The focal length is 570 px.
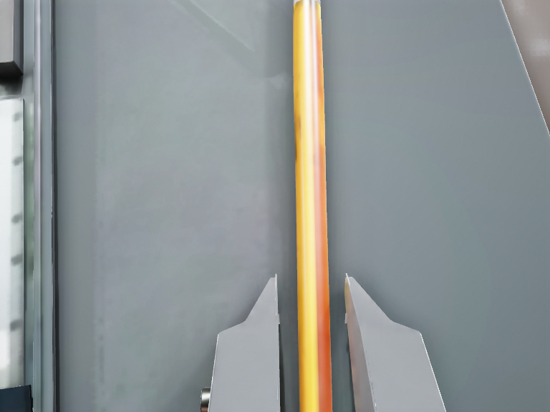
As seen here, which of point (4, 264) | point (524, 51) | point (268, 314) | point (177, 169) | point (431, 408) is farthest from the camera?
point (524, 51)

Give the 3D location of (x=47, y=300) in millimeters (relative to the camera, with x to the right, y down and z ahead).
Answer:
(-58, 24, 146)

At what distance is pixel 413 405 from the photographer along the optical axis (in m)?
0.101

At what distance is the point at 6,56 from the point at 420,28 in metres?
0.128

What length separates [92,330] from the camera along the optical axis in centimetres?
15.3

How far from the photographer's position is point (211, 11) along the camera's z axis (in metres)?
0.190

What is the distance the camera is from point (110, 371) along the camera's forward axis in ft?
0.488

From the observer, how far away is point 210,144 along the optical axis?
0.567 ft

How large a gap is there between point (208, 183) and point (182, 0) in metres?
0.068

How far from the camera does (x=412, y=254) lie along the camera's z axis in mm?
160

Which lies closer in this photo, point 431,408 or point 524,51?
point 431,408

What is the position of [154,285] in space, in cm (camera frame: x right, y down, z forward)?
(-3.3, 2.2, 15.7)

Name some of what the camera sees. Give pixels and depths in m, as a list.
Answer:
- orange handled brush (308, 314): 0.146 m

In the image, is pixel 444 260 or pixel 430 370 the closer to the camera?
pixel 430 370

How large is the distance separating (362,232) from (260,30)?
76 mm

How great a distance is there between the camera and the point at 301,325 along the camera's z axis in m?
0.147

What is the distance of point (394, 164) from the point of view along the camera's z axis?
0.170 metres

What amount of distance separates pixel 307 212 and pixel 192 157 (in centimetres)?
4.0
